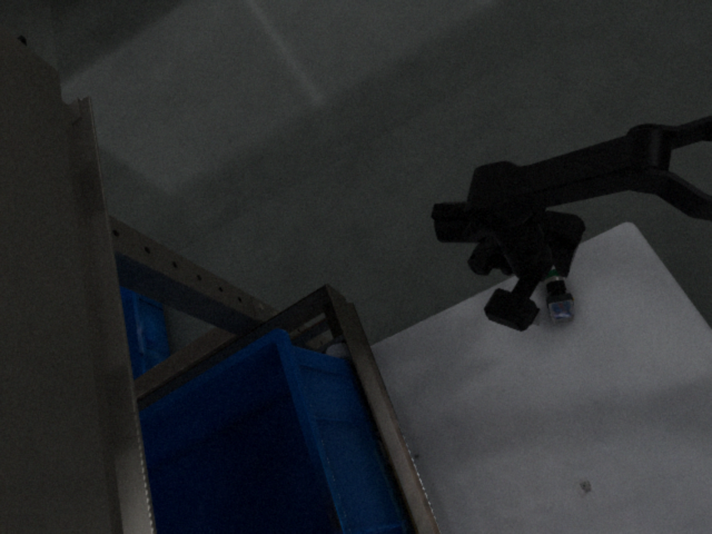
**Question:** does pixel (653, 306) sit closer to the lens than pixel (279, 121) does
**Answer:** Yes.

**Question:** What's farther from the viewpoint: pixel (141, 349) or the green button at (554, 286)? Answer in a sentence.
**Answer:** Of pixel (141, 349) and the green button at (554, 286), the one farther from the camera is pixel (141, 349).

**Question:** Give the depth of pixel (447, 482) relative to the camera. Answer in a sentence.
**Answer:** The z-distance from the camera to pixel (447, 482) is 0.85 meters.

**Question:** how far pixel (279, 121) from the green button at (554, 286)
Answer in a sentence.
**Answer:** The actual distance between pixel (279, 121) and the green button at (554, 286) is close to 1.76 meters.

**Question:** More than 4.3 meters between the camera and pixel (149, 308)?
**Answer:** No.

